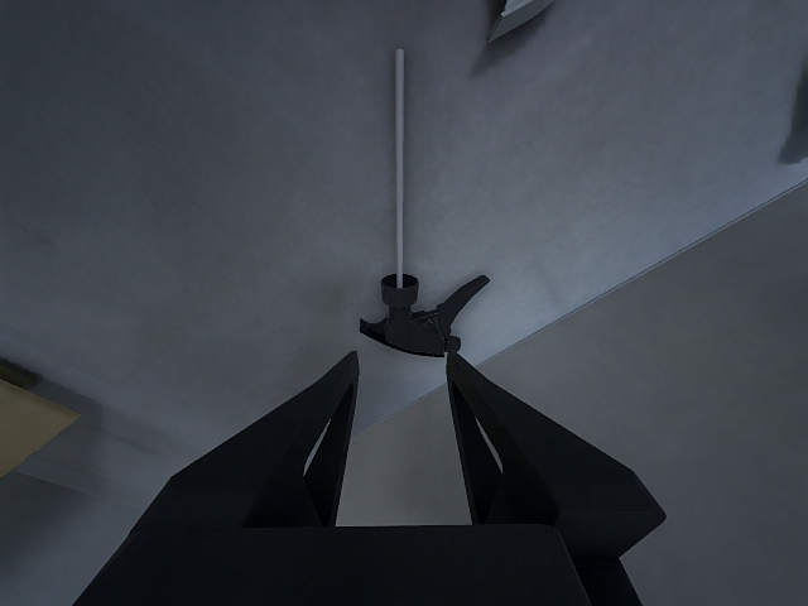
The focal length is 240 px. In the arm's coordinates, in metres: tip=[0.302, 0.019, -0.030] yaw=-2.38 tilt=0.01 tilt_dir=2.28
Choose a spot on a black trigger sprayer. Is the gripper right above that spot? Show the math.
Black trigger sprayer: pixel (414, 326)
Going straight down, the gripper lands at: (402, 303)
Gap right in the image ~ 0.011 m
Gap up in the image ~ -0.025 m
Image right, in the arm's axes = (cos(yaw), sin(yaw)) = (cos(-2.38), sin(-2.38)) = (-0.724, -0.690)
Image up, in the arm's axes = (-sin(yaw), cos(yaw)) = (0.690, -0.724)
Move = gap right * image right + gap up * image up = 0.011 * (-0.724, -0.690) + (-0.025) * (0.690, -0.724) = (-0.025, 0.011) m
New position = tip + move = (0.302, 0.019) + (-0.025, 0.011) = (0.277, 0.030) m
Distance to move = sqrt((-0.025)**2 + 0.011**2) = 0.027 m
Lined up (within 0.02 m)? 0.027 >= 0.02, so no
